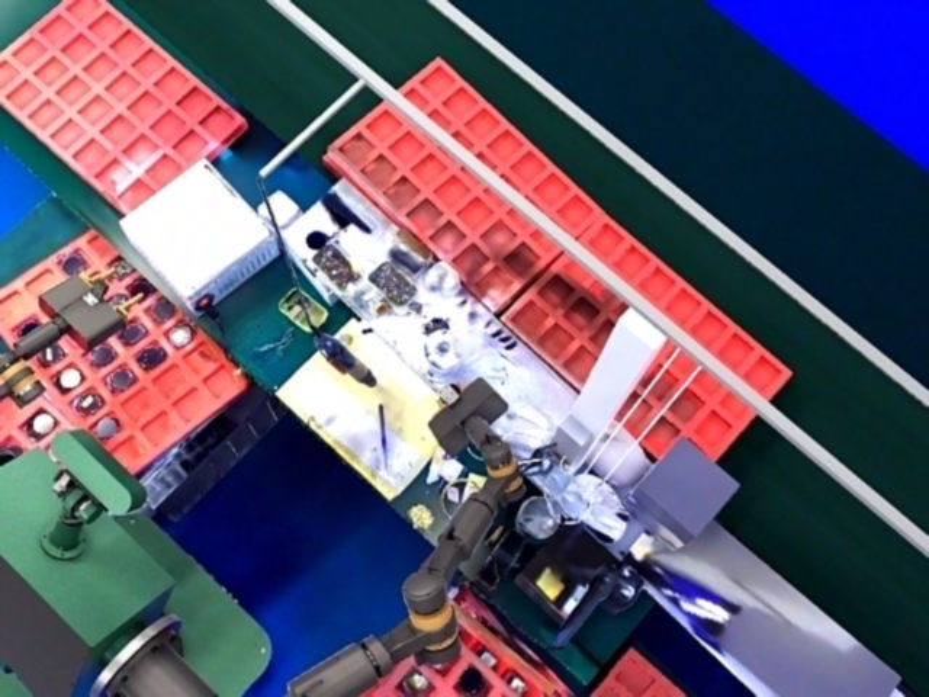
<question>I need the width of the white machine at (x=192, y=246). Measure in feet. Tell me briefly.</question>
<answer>In reality, the white machine at (x=192, y=246) is 0.7 ft wide.</answer>
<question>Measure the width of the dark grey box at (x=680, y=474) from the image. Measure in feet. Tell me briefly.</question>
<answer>The real width of the dark grey box at (x=680, y=474) is roughly 0.4 ft.</answer>
